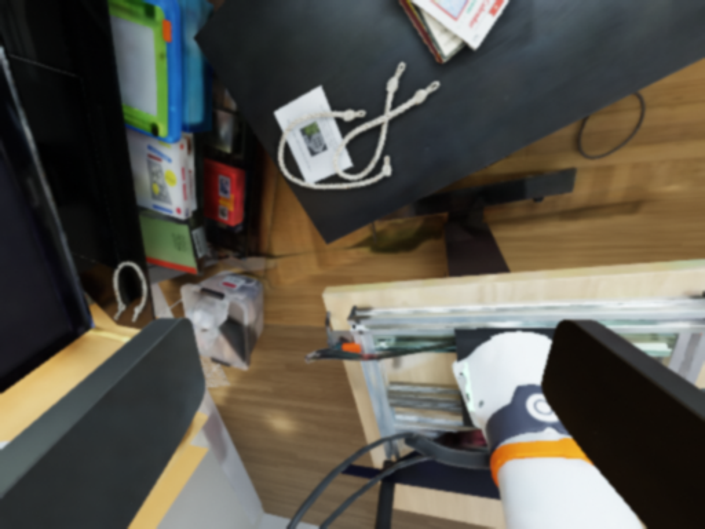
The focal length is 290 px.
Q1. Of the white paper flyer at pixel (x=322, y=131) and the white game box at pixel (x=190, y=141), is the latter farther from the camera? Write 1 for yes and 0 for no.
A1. 1

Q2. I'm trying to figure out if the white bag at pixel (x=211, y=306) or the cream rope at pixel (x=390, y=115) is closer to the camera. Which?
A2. I'd say the cream rope.

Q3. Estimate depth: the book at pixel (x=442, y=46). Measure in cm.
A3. Looks like 52.1 centimeters.

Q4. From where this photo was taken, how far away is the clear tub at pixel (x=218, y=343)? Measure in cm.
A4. 161.7 centimeters or so.

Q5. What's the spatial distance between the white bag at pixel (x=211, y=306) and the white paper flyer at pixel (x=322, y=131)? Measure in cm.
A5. That's roughly 115.0 centimeters.

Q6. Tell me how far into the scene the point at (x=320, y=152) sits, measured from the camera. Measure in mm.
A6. Around 688 millimeters.

